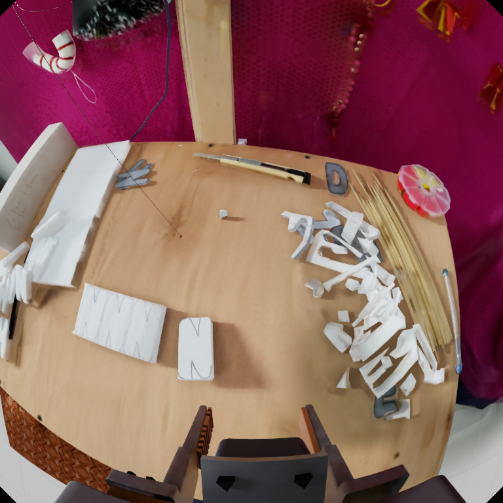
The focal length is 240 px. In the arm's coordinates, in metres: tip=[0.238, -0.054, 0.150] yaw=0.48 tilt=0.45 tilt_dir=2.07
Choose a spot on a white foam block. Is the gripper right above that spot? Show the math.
White foam block: at (122, 324)
Where the gripper would land: (255, 390)
Gap right in the image ≈ -0.144 m
Gap up in the image ≈ 0.061 m
Image right, in the arm's axes = (cos(yaw), sin(yaw)) = (cos(0.48), sin(0.48)) = (0.887, 0.462)
Image up, in the arm's axes = (-sin(yaw), cos(yaw)) = (-0.462, 0.887)
Move = gap right × image right + gap up × image up = -0.144 × (0.887, 0.462) + 0.061 × (-0.462, 0.887) = (-0.156, -0.012) m
New position = tip + move = (0.238, -0.054) + (-0.156, -0.012) = (0.082, -0.066) m
Distance to move = √((-0.156)² + (-0.012)²) = 0.156 m
Lined up (within 0.02 m)? 0.156 ≥ 0.02, so no
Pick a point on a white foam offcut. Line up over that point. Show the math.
White foam offcut: at (422, 338)
Where the gripper would land: (255, 390)
Gap right in the image ≈ 0.189 m
Gap up in the image ≈ 0.037 m
Image right, in the arm's axes = (cos(yaw), sin(yaw)) = (cos(0.48), sin(0.48)) = (0.887, 0.462)
Image up, in the arm's axes = (-sin(yaw), cos(yaw)) = (-0.462, 0.887)
Move = gap right × image right + gap up × image up = 0.189 × (0.887, 0.462) + 0.037 × (-0.462, 0.887) = (0.151, 0.120) m
New position = tip + move = (0.238, -0.054) + (0.151, 0.120) = (0.389, 0.066) m
Distance to move = √(0.151² + 0.120²) = 0.193 m
Lined up to begin with (within 0.02 m)? 0.193 ≥ 0.02, so no
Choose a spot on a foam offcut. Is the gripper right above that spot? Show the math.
Foam offcut: at (401, 412)
Where the gripper would land: (255, 390)
Gap right in the image ≈ 0.162 m
Gap up in the image ≈ -0.047 m
Image right, in the arm's axes = (cos(yaw), sin(yaw)) = (cos(0.48), sin(0.48)) = (0.887, 0.462)
Image up, in the arm's axes = (-sin(yaw), cos(yaw)) = (-0.462, 0.887)
Move = gap right × image right + gap up × image up = 0.162 × (0.887, 0.462) + (-0.047) × (-0.462, 0.887) = (0.165, 0.033) m
New position = tip + move = (0.238, -0.054) + (0.165, 0.033) = (0.403, -0.021) m
Distance to move = √(0.165² + 0.033²) = 0.168 m
Lined up (within 0.02 m)? 0.168 ≥ 0.02, so no
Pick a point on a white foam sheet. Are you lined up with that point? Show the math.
White foam sheet: at (93, 165)
Where the gripper would land: (255, 390)
Gap right in the image ≈ -0.274 m
Gap up in the image ≈ 0.312 m
Image right, in the arm's axes = (cos(yaw), sin(yaw)) = (cos(0.48), sin(0.48)) = (0.887, 0.462)
Image up, in the arm's axes = (-sin(yaw), cos(yaw)) = (-0.462, 0.887)
Move = gap right × image right + gap up × image up = -0.274 × (0.887, 0.462) + 0.312 × (-0.462, 0.887) = (-0.387, 0.150) m
New position = tip + move = (0.238, -0.054) + (-0.387, 0.150) = (-0.149, 0.096) m
Distance to move = √((-0.387)² + 0.150²) = 0.415 m
Lined up (within 0.02 m)? 0.415 ≥ 0.02, so no
